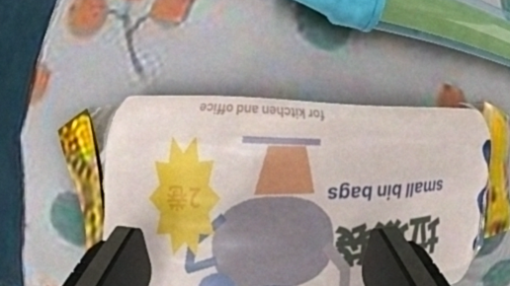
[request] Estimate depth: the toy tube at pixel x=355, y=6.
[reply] It's about 0.104 meters away.
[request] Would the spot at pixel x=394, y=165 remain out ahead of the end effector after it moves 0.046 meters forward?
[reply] No
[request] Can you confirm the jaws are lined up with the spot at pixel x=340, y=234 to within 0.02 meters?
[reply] No
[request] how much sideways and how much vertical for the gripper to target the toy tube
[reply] Go 0.038 meters to the right and 0.076 meters up.
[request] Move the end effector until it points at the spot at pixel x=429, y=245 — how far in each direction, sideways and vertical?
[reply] I'd say 0.071 meters to the right and 0.016 meters down.
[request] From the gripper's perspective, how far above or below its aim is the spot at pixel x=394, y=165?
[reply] Moving 0.018 meters up aligns it.
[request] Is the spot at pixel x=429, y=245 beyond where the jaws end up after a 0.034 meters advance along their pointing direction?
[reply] No
